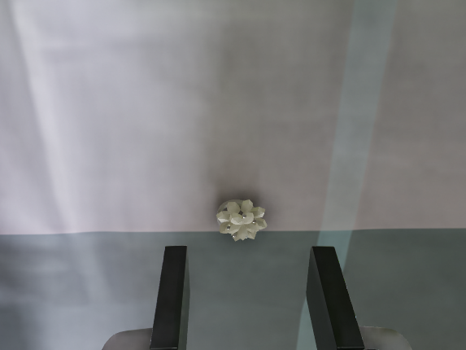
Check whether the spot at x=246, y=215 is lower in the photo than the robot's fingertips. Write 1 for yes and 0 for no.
0
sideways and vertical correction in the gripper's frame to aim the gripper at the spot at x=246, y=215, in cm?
0.1 cm right and 1.1 cm down
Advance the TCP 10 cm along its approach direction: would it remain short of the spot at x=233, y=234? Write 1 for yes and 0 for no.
0
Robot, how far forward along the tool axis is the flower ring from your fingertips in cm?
around 4.1 cm
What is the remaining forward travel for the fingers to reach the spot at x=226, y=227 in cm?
around 4.2 cm
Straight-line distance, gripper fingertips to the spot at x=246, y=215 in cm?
around 4.2 cm
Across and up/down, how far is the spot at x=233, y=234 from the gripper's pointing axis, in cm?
0.4 cm left and 2.1 cm down
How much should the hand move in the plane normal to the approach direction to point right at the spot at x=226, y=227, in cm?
0.7 cm left and 1.9 cm down
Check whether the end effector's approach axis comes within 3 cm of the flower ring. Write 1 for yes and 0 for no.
1
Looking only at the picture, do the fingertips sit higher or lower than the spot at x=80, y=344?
higher
